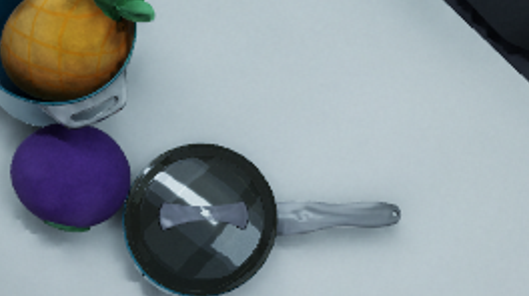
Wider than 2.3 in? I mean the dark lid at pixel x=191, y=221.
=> Yes
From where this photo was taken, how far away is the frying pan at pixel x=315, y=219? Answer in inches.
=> 28.1 in
